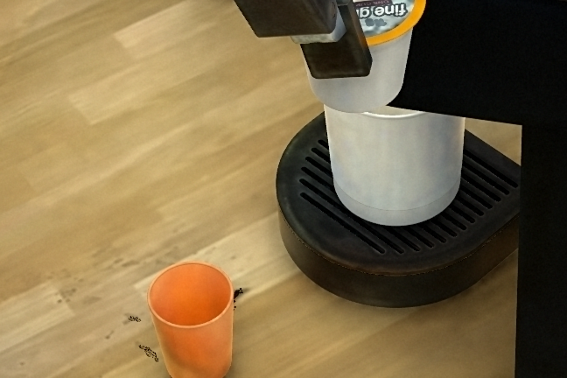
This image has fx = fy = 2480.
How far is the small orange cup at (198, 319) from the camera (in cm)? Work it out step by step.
Real size ≈ 3.8 cm
Edges: (152, 319), (232, 319)
Apparent size = 232 − 152 = 80 px
Depth = focal length × real size ÷ apparent size = 2480 × 3.8 ÷ 80 = 117.8 cm
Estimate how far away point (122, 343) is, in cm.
122.1
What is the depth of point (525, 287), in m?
1.118
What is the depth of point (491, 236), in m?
1.220
